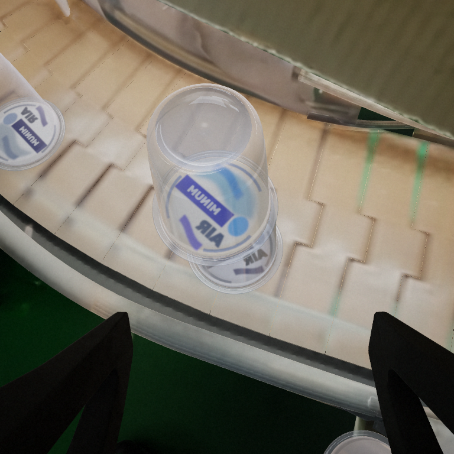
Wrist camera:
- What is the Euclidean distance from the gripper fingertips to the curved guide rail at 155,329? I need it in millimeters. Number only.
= 134
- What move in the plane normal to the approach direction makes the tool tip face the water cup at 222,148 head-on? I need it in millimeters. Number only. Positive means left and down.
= (+9, -30)
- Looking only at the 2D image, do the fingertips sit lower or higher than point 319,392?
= higher
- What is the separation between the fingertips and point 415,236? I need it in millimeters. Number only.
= 229
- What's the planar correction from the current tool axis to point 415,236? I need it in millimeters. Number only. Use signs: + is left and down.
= (-124, +70)
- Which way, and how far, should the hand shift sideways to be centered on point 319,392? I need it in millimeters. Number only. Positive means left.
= -41
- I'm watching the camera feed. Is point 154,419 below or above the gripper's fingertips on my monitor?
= below
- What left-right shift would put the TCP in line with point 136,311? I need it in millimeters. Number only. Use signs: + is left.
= +60
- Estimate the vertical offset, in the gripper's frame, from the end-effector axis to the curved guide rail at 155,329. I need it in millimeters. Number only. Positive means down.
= +83
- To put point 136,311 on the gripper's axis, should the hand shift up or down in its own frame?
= down
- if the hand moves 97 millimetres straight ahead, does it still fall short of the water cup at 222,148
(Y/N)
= N
